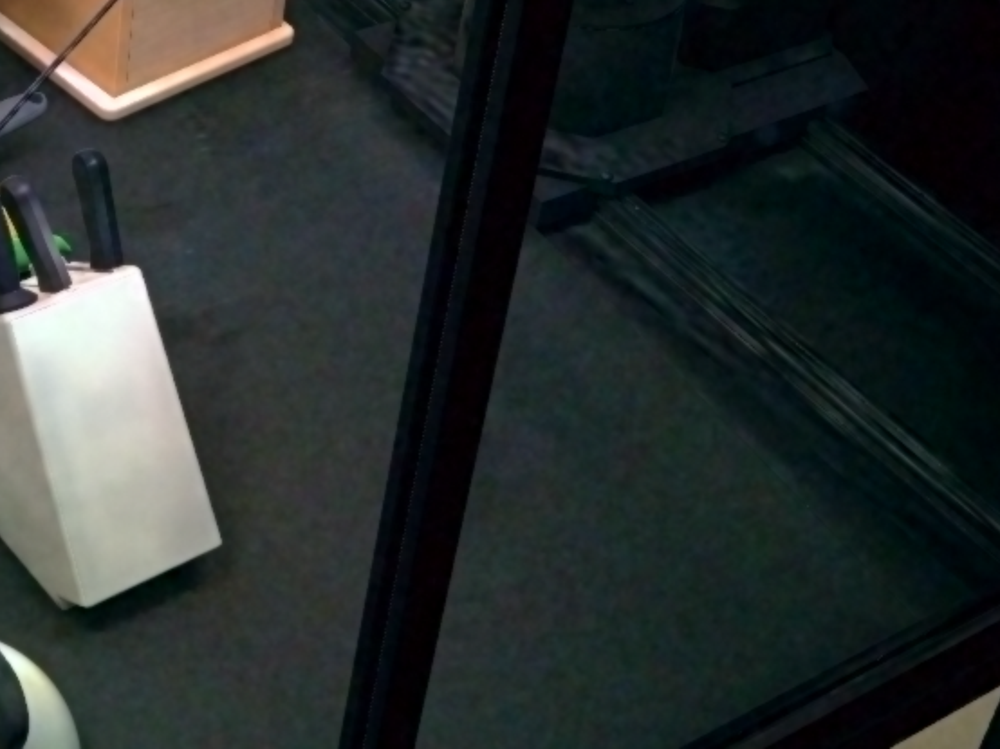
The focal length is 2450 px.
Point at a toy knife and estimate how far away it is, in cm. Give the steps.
Pixel: (101, 213)
Edge pixels: (94, 272), (100, 151)
Size in the image = sqrt((100 - 94)^2 + (272 - 151)^2) = 121 px
Physical size ≈ 5.5 cm
Depth = focal length * physical size / size in the image = 2450 * 5.5 / 121 = 111.4 cm
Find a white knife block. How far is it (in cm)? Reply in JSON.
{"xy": [64, 477], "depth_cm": 108.2}
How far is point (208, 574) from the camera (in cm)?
114.5
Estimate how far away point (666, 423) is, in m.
1.269
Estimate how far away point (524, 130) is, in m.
0.716
